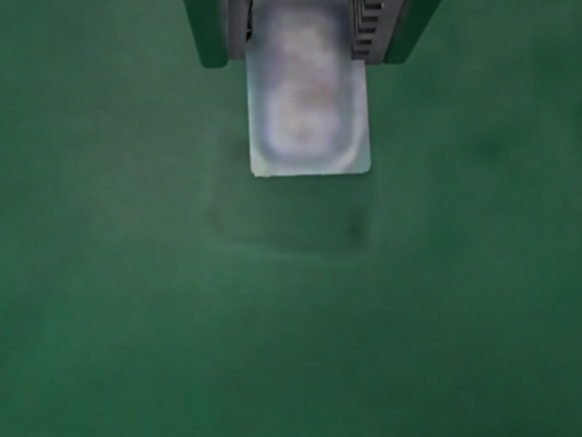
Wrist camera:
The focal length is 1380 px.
1. What depth would a depth sensor at the camera report for the surface at column 511, row 171?
about 25.8 centimeters
2. What's the distance from my viewpoint to the surface at column 524, row 145?
about 25.8 centimeters
3. Between the surface at column 459, row 258 and the surface at column 524, row 145, what's the distance?
about 2.4 centimeters
4. the camera and the surface at column 487, row 375 more than 10 centimeters apart?
yes
